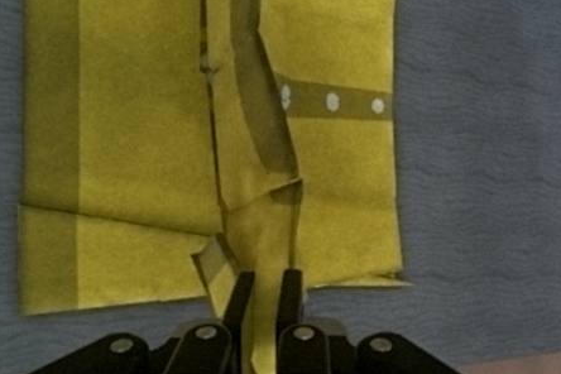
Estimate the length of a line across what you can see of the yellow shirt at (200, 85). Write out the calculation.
True span ≈ 22.9 cm
Edge pixels: (22, 88), (391, 82)
Span in the image = sqrt((391 - 22)^2 + (88 - 82)^2) = 369 px
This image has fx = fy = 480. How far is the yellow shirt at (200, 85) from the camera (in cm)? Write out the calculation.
Depth = focal length * true span / span in the image = 480 * 22.9 / 369 = 29.8 cm
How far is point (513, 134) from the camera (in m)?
0.41
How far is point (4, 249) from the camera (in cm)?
25.5
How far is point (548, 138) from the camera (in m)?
0.42
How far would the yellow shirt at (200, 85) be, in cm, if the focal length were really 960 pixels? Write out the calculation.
Depth = focal length * true span / span in the image = 960 * 22.9 / 369 = 59.6 cm
